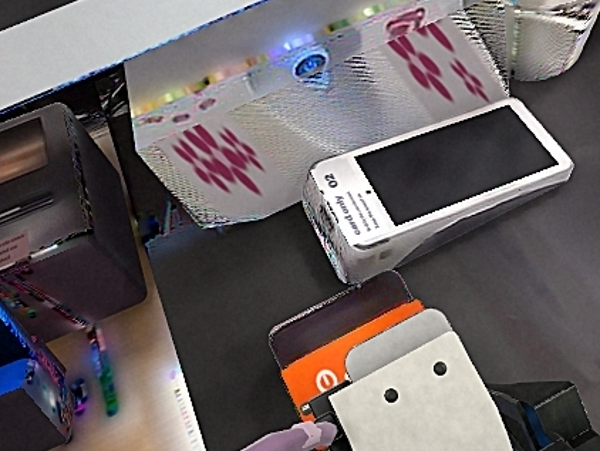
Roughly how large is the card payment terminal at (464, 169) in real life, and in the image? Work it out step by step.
Real span ≈ 17.5 cm
Opposite edges: (315, 230), (549, 135)
Apparent span = √((549 − 315)² + (230 − 135)²) = 253 px
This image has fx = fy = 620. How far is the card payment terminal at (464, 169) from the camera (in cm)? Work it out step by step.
Distance from the camera = focal length × real span / apparent span = 620 × 17.5 / 253 = 42.9 cm
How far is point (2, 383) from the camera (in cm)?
42.7
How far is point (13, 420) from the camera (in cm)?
43.1
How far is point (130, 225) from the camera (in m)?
0.564
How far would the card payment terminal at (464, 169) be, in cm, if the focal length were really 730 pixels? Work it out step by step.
Distance from the camera = focal length × real span / apparent span = 730 × 17.5 / 253 = 50.5 cm
